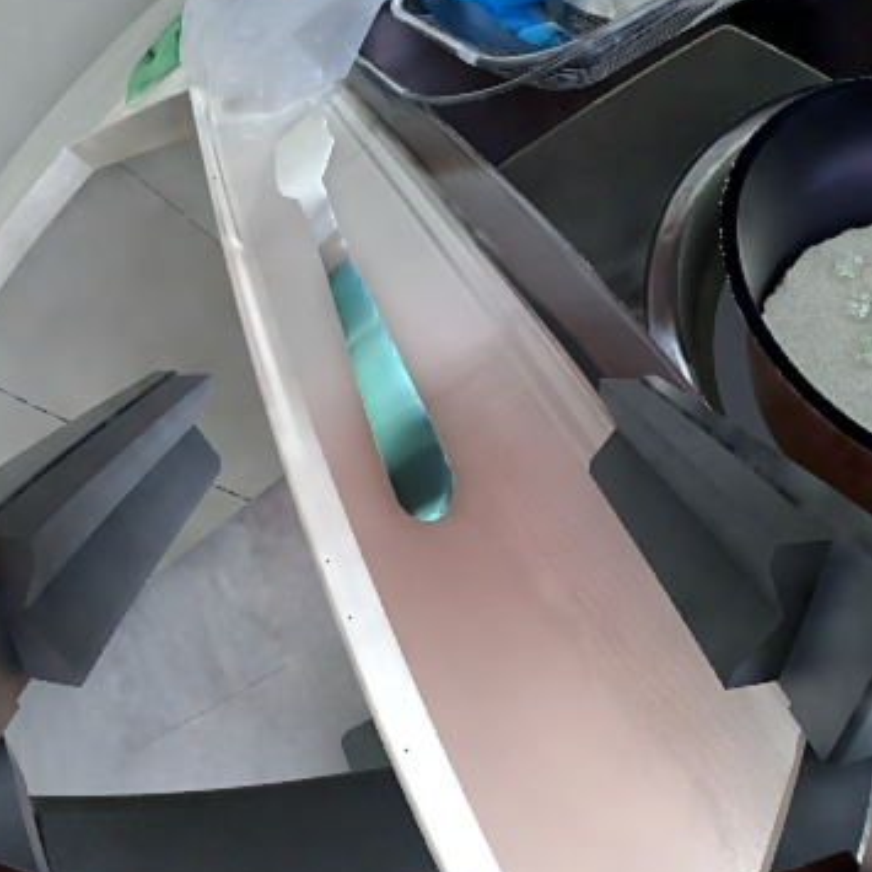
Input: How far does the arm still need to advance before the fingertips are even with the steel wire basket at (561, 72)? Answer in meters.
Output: The steel wire basket at (561, 72): 0.186 meters.
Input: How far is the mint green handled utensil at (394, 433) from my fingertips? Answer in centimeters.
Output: 6.7 centimeters away.
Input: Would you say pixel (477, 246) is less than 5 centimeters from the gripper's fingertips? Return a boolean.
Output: False
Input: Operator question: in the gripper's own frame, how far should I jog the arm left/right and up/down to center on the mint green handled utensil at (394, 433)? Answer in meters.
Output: It's 0.005 meters left and 0.028 meters down in the gripper's frame.
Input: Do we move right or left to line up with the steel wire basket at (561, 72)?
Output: Right, I think.
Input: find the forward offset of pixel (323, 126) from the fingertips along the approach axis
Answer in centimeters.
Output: 21.6 centimeters.
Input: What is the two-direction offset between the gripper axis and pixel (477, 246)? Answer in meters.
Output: The in-plane displacement from the gripper axis to pixel (477, 246) amounts to 0.025 meters right and 0.028 meters up.
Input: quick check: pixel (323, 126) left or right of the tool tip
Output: From what I can see, left.
